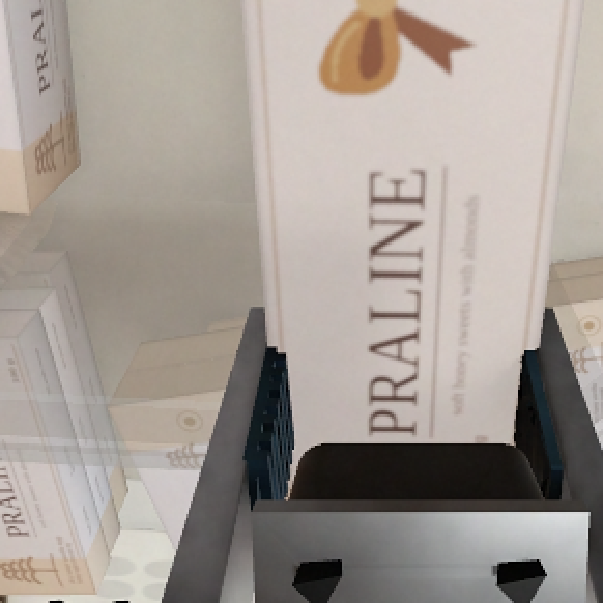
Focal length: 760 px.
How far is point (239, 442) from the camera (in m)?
0.124
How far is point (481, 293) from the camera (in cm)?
13.8
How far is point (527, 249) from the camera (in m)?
0.134
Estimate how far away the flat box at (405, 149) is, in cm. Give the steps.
Physical span ≈ 5.2 cm
Opposite edges: (252, 149), (565, 149)
Span in pixels = 565 − 252 = 313 px
Depth = focal length × physical span ÷ span in pixels = 760 × 5.2 ÷ 313 = 12.6 cm
